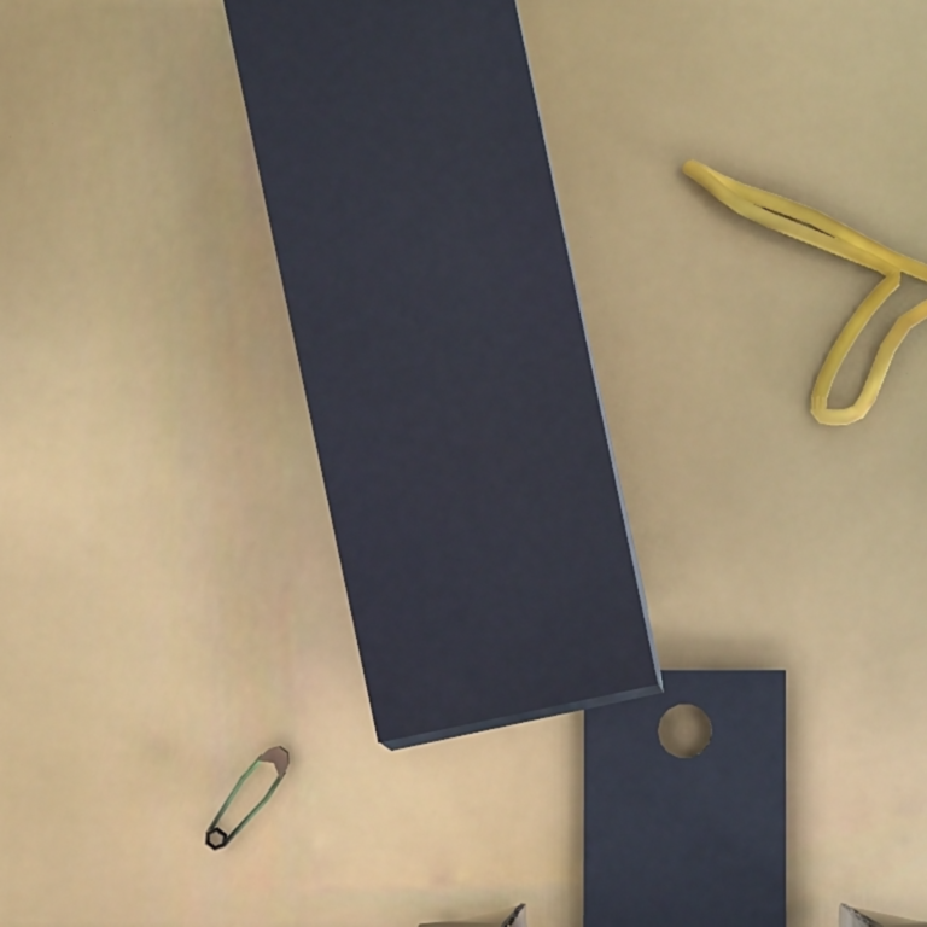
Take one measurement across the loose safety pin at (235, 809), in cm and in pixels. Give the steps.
True size ≈ 2.0 cm
Edges: (205, 844), (287, 751)
Apparent size = √((287 - 205)² + (844 - 751)²) = 124 px
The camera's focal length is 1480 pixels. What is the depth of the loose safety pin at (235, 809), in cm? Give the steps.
Depth = focal length × true size / apparent size = 1480 × 2.0 / 124 = 23.9 cm
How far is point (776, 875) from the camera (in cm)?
22.8
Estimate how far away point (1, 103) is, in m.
0.235
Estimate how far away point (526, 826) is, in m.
0.234
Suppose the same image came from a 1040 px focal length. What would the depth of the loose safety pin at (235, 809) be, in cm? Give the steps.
Depth = focal length × true size / apparent size = 1040 × 2.0 / 124 = 16.8 cm
